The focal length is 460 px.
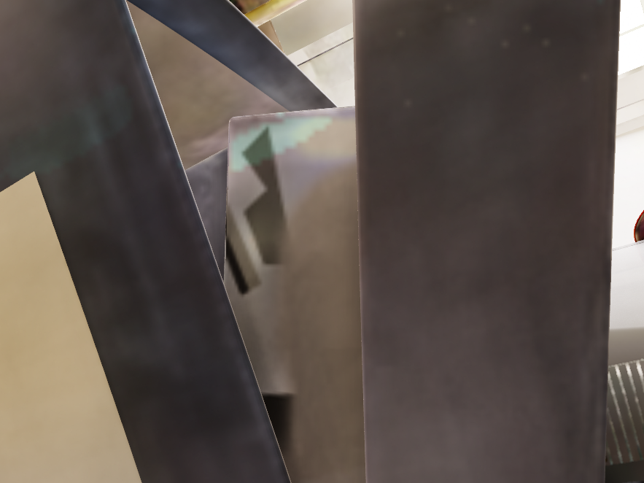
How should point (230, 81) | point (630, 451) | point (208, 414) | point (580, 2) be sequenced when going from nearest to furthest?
1. point (580, 2)
2. point (208, 414)
3. point (230, 81)
4. point (630, 451)

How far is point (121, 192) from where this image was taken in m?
0.10

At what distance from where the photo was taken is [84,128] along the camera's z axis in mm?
101

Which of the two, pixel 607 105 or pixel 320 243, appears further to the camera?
pixel 320 243

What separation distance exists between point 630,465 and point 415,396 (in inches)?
15.20

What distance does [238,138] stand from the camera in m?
0.13

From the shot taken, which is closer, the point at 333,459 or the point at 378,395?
the point at 378,395

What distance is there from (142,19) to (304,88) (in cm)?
10.8

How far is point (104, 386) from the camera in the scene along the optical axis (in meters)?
0.10

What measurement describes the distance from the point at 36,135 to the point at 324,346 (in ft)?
0.27

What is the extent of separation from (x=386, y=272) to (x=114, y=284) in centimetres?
6.5

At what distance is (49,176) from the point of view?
104mm

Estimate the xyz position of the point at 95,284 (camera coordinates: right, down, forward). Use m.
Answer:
(-0.049, 0.009, 0.101)

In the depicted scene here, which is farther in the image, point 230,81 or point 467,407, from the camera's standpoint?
point 230,81

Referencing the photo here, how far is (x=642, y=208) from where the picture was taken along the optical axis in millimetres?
1394

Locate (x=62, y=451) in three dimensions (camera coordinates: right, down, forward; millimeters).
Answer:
(-58, 47, 104)

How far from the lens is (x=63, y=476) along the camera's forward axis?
0.342ft

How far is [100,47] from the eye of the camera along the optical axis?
0.324 ft

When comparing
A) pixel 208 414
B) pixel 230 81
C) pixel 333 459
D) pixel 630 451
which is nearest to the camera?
pixel 208 414

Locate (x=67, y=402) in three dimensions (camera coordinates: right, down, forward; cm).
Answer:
(-5.6, 3.6, 10.4)

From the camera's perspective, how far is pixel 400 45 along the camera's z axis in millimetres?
57

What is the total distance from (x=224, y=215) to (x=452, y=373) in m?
0.10

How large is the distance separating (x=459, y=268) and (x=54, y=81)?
97mm
